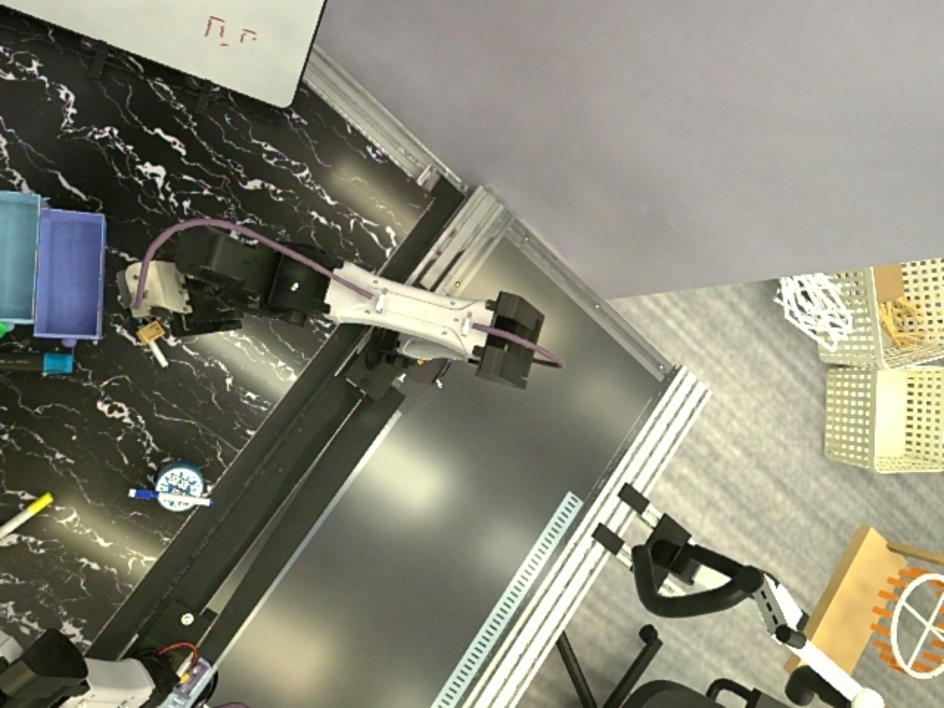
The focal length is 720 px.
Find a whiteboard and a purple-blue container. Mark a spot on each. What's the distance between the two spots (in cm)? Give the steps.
Whiteboard: pixel (229, 56), depth ~ 103.3 cm
Purple-blue container: pixel (81, 238), depth ~ 102.1 cm
Gap in the image plane ~ 33.3 cm
Depth gap = 103.3 - 102.1 = 1.2 cm
Straight-line distance = sqrt(gap in the image plane**2 + depth gap**2) = sqrt(33.3**2 + 1.2**2) = 33.3 cm
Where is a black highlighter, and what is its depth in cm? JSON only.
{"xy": [36, 359], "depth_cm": 99.0}
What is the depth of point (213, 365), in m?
1.09
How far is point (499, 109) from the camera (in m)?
1.03
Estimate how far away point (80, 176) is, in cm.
102.2
